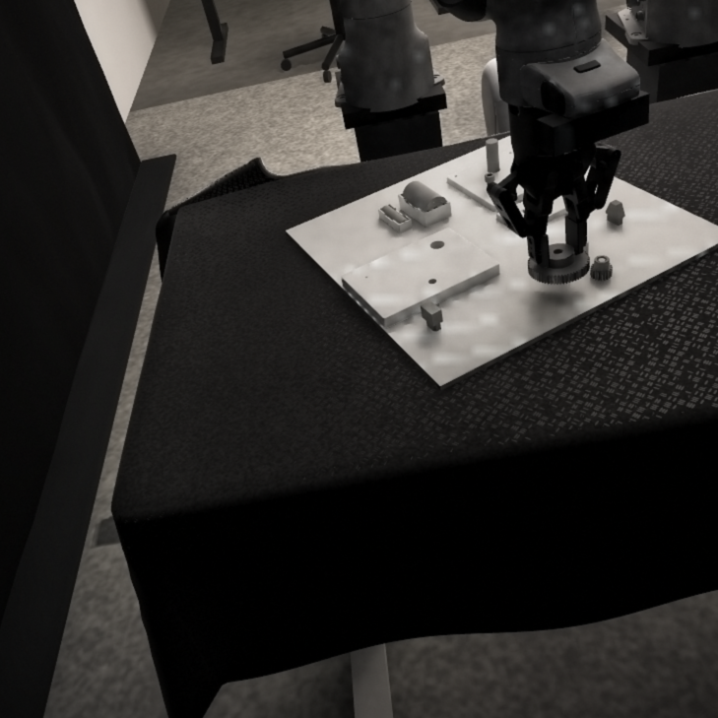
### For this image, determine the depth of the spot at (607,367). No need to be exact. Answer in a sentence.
That's 69 cm.

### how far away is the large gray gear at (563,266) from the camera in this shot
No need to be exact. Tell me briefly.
Around 74 cm.

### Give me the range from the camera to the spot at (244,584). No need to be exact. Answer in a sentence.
It's about 72 cm away.

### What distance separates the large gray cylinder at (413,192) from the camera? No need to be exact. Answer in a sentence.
Its depth is about 94 cm.

